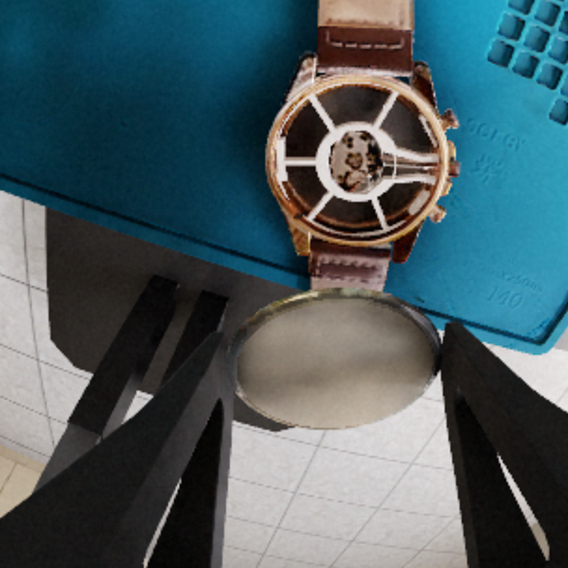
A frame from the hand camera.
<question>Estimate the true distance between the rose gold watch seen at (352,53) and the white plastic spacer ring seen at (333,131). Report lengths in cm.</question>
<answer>2.1 cm</answer>
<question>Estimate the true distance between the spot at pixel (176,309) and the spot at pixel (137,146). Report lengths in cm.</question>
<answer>80.0 cm</answer>
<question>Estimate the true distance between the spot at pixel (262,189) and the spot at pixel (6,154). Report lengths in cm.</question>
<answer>9.2 cm</answer>
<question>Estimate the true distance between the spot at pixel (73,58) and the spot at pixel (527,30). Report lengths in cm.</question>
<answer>13.0 cm</answer>
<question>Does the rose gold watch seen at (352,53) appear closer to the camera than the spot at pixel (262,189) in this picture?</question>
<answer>yes</answer>
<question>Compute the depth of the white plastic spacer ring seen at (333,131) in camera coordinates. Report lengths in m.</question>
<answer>0.124 m</answer>
